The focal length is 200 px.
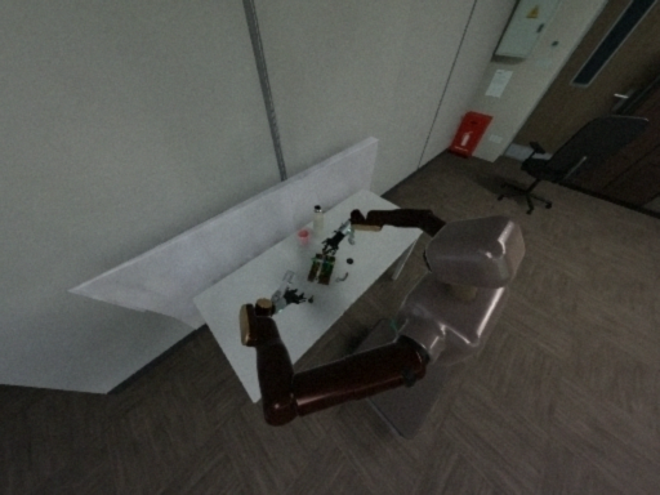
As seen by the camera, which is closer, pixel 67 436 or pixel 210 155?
pixel 210 155

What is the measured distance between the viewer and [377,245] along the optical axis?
1251 mm

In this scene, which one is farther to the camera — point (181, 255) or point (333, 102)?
point (333, 102)

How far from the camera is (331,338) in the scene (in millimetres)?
1603

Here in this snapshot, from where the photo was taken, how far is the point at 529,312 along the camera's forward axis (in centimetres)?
175.3

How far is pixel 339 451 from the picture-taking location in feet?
3.928

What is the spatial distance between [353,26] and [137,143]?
1.322 metres

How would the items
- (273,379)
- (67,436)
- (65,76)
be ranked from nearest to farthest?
(273,379)
(65,76)
(67,436)

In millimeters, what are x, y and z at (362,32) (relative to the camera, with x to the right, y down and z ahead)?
(204, -1329, 1218)

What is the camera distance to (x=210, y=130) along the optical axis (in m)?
0.937

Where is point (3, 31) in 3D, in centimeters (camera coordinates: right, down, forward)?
(-84.6, -55.9, 50.9)

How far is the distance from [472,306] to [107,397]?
225.1 centimetres

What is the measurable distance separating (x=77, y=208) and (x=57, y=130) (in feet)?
0.904

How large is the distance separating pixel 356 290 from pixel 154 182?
1087 millimetres

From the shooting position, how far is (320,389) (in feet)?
1.368

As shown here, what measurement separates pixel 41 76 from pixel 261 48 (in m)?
0.746

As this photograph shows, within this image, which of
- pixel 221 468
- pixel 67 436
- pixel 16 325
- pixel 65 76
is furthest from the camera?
pixel 67 436

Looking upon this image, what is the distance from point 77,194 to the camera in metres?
0.749

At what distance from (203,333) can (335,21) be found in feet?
7.490

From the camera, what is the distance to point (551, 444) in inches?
48.27

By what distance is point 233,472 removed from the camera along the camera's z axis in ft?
3.743

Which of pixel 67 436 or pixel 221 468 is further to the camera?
pixel 67 436

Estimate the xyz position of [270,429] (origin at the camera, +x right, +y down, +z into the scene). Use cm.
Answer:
(-38.3, 116.4, 125.6)
